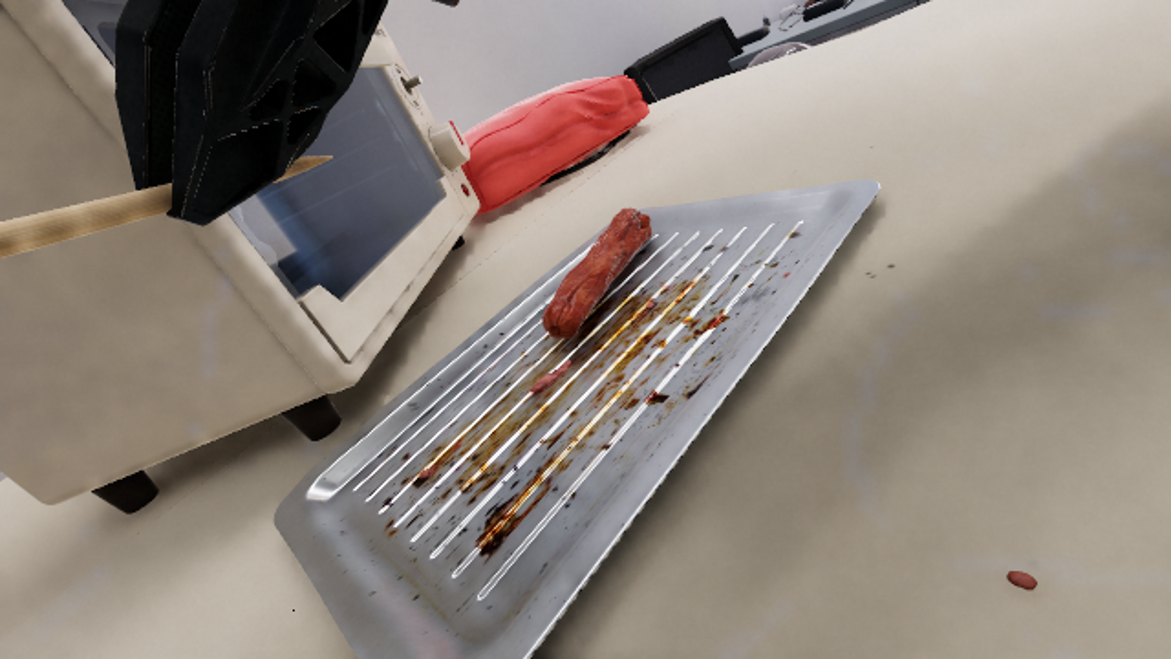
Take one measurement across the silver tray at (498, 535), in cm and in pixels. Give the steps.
Real size ≈ 21.8 cm
Edge pixels: (340, 629), (874, 181)
Size in pixels = √((874 − 340)² + (629 − 181)²) = 697 px
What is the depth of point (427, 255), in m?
0.328
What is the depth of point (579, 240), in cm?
32.2
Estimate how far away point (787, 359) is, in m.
0.144
